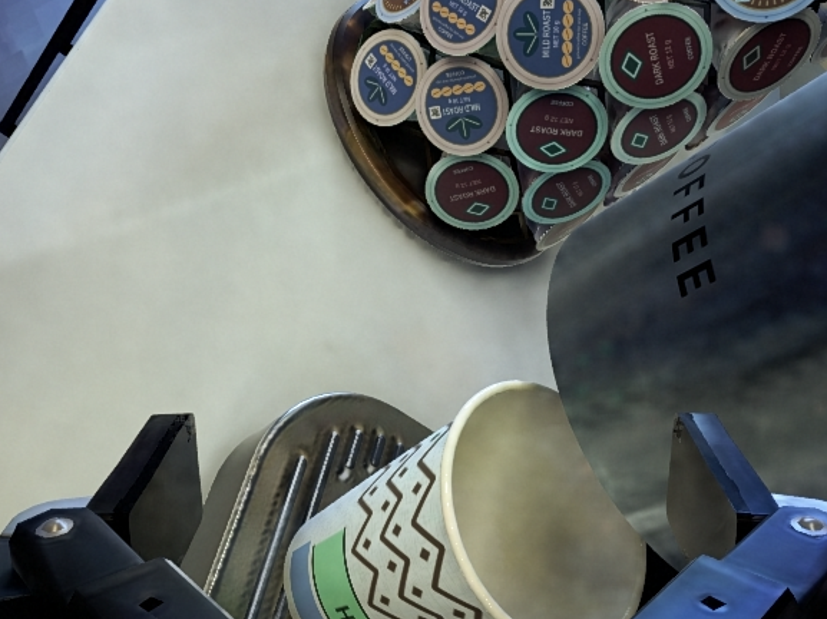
Input: Are the gripper and the surface at column 615, row 72 aligned to within 2 inches?
A: Yes B: No
Output: B
Input: Are the gripper and the dark roast coffee pod at column 634, row 66 aligned to within 2 inches?
A: Yes B: No
Output: B
Input: Are the gripper and the surface at column 751, row 238 aligned to within 1.8 inches?
A: Yes B: No
Output: B
